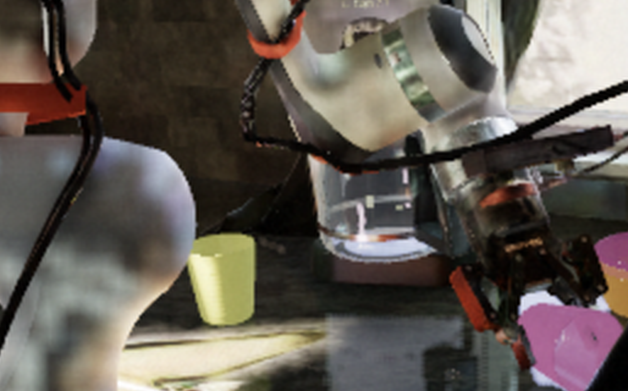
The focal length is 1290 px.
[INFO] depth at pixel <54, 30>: 81.0 cm
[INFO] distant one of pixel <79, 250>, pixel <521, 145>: pixel <521, 145>
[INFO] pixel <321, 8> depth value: 140.4 cm
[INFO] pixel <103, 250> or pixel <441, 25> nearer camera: pixel <103, 250>
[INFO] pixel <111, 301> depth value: 79.1 cm
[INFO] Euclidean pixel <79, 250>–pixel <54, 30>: 14.3 cm
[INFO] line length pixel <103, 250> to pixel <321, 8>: 68.9 cm
